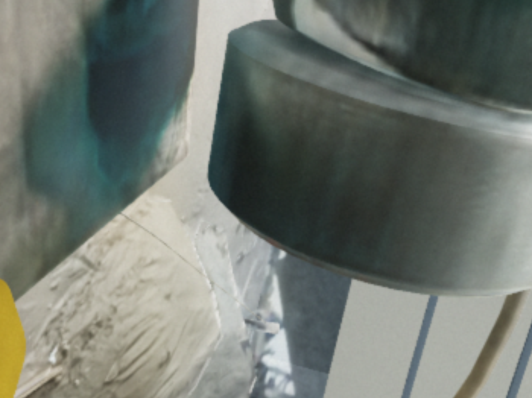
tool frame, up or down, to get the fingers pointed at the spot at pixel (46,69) You'd move up.
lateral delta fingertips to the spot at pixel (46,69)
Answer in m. Looks like 0.057 meters to the left.
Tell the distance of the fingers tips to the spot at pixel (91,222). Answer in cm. Looks like 8.9 centimeters.
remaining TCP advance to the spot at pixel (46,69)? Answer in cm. Approximately 4.9 centimeters.
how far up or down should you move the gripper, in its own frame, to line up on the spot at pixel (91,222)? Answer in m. Move 0.018 meters down.
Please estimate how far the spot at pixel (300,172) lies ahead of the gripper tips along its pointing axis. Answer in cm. Roughly 2.4 centimeters ahead of the tips.
